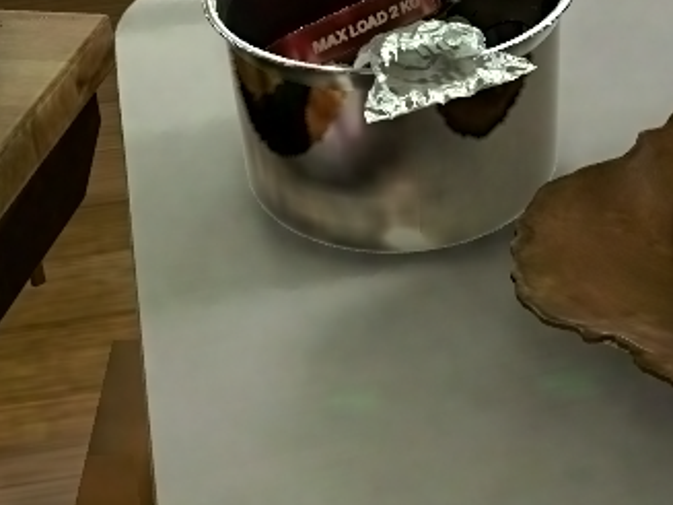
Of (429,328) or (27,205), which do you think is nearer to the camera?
(429,328)

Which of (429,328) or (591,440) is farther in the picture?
(429,328)

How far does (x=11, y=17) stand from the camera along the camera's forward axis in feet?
3.093

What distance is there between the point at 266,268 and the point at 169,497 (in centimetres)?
15.2

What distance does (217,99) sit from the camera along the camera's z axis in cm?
87.3

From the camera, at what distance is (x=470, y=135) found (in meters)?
0.702

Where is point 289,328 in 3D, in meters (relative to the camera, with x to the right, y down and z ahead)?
(-0.021, 0.034, 0.703)

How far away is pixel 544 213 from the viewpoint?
27.01 inches

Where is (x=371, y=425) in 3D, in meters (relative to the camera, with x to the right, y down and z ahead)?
(0.014, 0.071, 0.646)

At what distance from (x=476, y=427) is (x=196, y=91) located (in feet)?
1.049

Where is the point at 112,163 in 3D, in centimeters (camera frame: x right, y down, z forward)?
(-31.3, -12.3, 223.5)

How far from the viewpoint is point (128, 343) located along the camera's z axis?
65.51 inches

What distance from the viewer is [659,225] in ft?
2.301

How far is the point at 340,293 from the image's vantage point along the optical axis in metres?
0.720

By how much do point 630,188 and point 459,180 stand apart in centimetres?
7.7

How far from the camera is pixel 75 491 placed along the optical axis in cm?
170.0

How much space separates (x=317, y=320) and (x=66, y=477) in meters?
1.073

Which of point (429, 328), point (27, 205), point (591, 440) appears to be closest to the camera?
point (591, 440)

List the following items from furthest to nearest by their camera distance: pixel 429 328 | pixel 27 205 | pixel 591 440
pixel 27 205 > pixel 429 328 > pixel 591 440

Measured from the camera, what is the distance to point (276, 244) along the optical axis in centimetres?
75.6

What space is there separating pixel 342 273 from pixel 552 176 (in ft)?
0.413

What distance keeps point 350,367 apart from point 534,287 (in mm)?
90

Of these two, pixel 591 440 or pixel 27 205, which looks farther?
pixel 27 205
